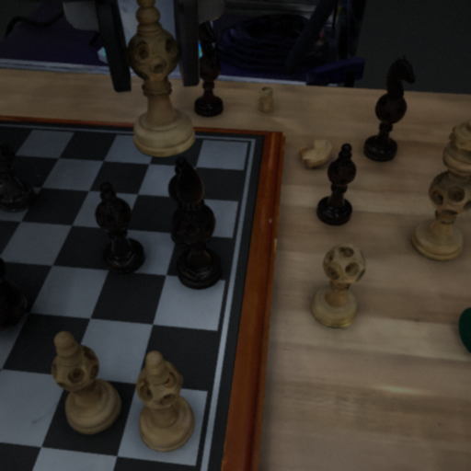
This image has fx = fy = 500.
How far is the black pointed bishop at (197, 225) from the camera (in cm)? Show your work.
True span ~ 2.6 cm
Endpoints: (172, 228), (216, 223)
Span in pixels = sqrt((216 - 172)**2 + (228 - 223)**2) = 44 px
Depth = focal length * true span / span in pixels = 500 * 2.6 / 44 = 29.5 cm
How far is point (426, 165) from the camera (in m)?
0.44
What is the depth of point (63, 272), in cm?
33.3
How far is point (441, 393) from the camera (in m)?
0.29
